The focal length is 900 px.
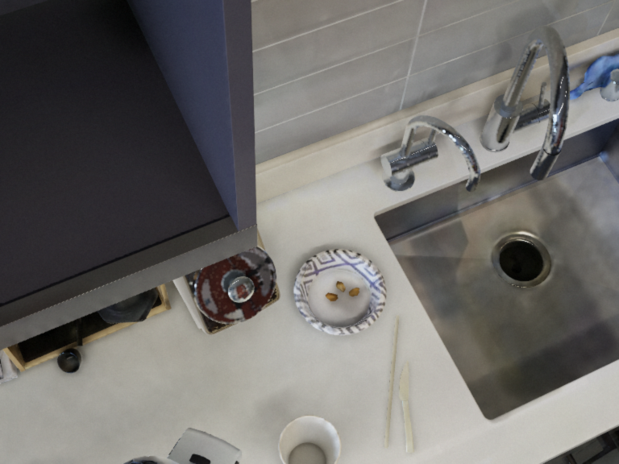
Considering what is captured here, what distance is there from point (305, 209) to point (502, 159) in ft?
1.22

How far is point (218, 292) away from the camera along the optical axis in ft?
4.30

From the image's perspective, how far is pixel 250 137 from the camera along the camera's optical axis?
69.1 cm

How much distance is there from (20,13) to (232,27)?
1.488ft

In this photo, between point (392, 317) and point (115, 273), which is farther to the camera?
point (392, 317)

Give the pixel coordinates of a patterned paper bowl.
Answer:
[341,317]

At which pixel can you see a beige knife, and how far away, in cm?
(405, 392), 141.9 cm

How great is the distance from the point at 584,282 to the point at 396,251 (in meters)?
0.36

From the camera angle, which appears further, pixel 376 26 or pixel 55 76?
pixel 376 26

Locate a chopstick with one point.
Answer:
[395, 349]

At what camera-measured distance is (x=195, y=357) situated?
4.697ft

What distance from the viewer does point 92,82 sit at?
897 mm

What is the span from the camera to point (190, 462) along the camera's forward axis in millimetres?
902

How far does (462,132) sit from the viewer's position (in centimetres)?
164.0

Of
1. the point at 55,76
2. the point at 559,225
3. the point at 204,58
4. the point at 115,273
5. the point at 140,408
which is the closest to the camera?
the point at 204,58

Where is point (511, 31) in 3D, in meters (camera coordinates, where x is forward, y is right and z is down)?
(1.467, 0.331, -0.329)

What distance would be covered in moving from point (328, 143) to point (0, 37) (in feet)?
2.23

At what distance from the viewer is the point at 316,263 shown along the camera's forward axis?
4.850 feet

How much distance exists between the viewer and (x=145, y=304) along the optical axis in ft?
4.68

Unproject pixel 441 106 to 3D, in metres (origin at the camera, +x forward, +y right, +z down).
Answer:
(1.547, 0.228, -0.216)

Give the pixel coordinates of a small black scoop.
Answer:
(71, 360)
